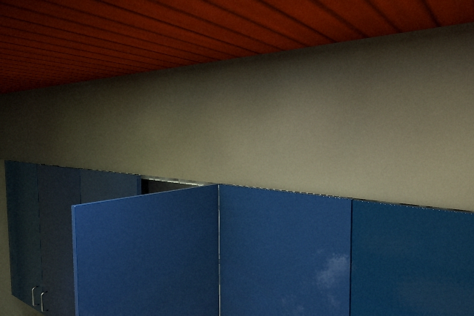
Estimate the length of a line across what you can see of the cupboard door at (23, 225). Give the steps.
True size ≈ 83.2 cm
Opposite edges: (22, 161), (25, 302)
Size in the image = sqrt((25 - 22)^2 + (302 - 161)^2) = 141 px
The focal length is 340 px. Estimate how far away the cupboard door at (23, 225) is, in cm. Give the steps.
Distance = focal length * true size / size in the image = 340 * 83.2 / 141 = 200.6 cm
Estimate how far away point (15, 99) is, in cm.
196.5
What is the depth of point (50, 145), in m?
1.764
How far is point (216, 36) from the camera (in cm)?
82.8
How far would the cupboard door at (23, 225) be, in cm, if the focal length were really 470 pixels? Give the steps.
Distance = focal length * true size / size in the image = 470 * 83.2 / 141 = 277.3 cm
